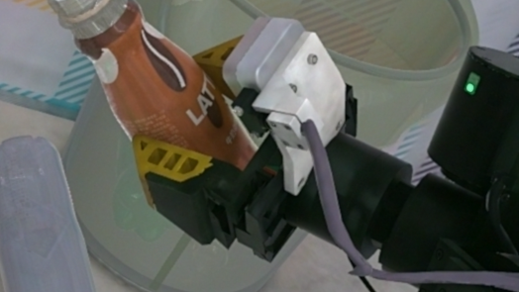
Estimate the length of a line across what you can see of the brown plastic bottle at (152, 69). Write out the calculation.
Real size ≈ 5.1 cm
Endpoints: (110, 106), (179, 47)
Size in pixels = √((179 − 110)² + (106 − 47)²) = 91 px
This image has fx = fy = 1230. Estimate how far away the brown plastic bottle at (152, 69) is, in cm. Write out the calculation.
Distance from the camera = focal length × real size / size in pixels = 1230 × 5.1 / 91 = 68.9 cm
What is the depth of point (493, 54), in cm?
60.9
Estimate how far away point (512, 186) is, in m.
0.571
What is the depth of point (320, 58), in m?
0.611
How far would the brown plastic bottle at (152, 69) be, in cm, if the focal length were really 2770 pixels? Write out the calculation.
Distance from the camera = focal length × real size / size in pixels = 2770 × 5.1 / 91 = 155.2 cm
